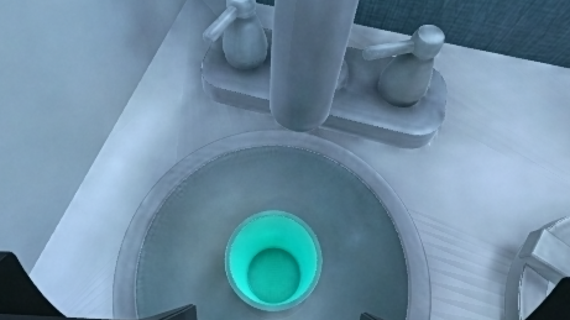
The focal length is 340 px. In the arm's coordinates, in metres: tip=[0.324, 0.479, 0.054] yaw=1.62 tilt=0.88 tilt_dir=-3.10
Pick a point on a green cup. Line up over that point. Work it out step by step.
Green cup: at (270, 250)
Going straight down, the gripper lands at: (275, 316)
Offset right in the picture ≈ -0.006 m
Offset up in the picture ≈ 0.041 m
Picture right, in the arm's axes = (cos(yaw), sin(yaw)) = (cos(1.62), sin(1.62)) = (-0.049, 0.999)
Picture up, in the arm's axes = (-sin(yaw), cos(yaw)) = (-0.999, -0.049)
Move = offset right × picture right + offset up × picture up = -0.006 × (-0.049, 0.999) + 0.041 × (-0.999, -0.049) = (-0.041, -0.008) m
New position = tip + move = (0.324, 0.479) + (-0.041, -0.008) = (0.283, 0.471) m
Length of the move = √((-0.041)² + (-0.008)²) = 0.042 m
Lined up to begin with (within 0.02 m)? 0.042 ≥ 0.02, so no
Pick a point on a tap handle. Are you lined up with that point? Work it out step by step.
Tap handle: at (393, 87)
Going straight down, the gripper lands at: (275, 316)
Offset right in the picture ≈ 0.061 m
Offset up in the picture ≈ 0.120 m
Picture right, in the arm's axes = (cos(yaw), sin(yaw)) = (cos(1.62), sin(1.62)) = (-0.049, 0.999)
Picture up, in the arm's axes = (-sin(yaw), cos(yaw)) = (-0.999, -0.049)
Move = offset right × picture right + offset up × picture up = 0.061 × (-0.049, 0.999) + 0.120 × (-0.999, -0.049) = (-0.123, 0.055) m
New position = tip + move = (0.324, 0.479) + (-0.123, 0.055) = (0.201, 0.534) m
Length of the move = √((-0.123)² + 0.055²) = 0.135 m
Lined up (within 0.02 m)? 0.135 ≥ 0.02, so no
